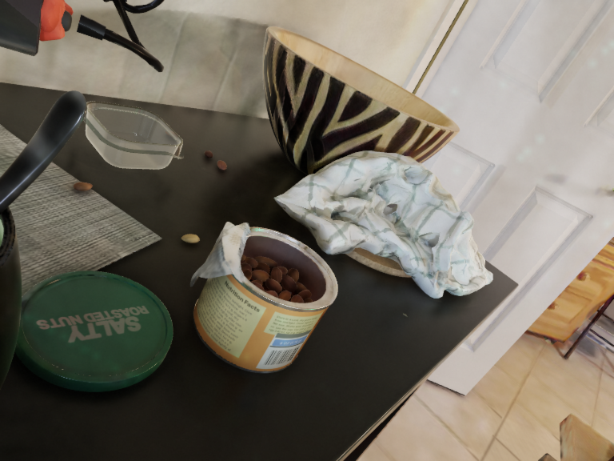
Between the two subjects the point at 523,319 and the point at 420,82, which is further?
the point at 523,319

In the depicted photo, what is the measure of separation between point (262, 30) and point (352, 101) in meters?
0.259

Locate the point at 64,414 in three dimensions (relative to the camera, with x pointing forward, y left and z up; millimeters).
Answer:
(219, 121, -91)

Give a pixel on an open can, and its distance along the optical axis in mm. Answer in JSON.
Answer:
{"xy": [246, 327], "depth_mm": 277}

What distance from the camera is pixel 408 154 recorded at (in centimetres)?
57.7

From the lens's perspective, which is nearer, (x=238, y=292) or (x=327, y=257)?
(x=238, y=292)

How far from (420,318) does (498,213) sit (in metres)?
0.984

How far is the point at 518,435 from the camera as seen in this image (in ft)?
5.296

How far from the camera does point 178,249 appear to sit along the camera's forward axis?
1.216 ft

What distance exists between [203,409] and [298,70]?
0.406 m

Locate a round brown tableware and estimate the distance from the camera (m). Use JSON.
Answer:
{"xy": [361, 254], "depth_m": 0.497}

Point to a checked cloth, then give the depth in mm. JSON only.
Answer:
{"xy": [442, 251], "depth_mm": 478}

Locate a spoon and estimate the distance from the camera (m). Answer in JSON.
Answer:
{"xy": [63, 111], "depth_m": 0.150}

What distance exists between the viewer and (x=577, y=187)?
1268 mm

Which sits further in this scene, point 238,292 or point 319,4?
point 319,4

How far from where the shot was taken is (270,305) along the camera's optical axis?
0.267 meters

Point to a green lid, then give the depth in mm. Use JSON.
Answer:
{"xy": [87, 335], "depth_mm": 252}

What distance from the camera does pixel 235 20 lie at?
63.5cm

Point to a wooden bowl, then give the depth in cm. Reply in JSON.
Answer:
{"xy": [342, 118], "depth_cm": 53.2}

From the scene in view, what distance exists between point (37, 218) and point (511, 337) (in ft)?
5.068

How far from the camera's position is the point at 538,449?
5.251ft

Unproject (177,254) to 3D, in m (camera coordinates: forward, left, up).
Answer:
(0.364, 0.106, -0.020)

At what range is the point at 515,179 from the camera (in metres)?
1.268
